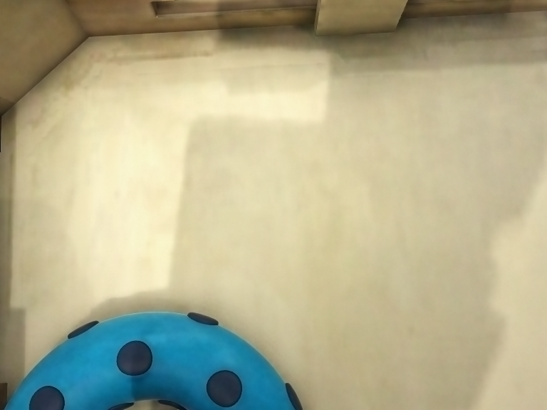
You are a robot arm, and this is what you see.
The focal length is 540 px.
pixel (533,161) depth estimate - 196 mm
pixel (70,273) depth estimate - 188 mm
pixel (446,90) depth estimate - 201 mm
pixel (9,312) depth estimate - 185 mm
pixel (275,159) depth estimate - 196 mm
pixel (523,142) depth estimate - 197 mm
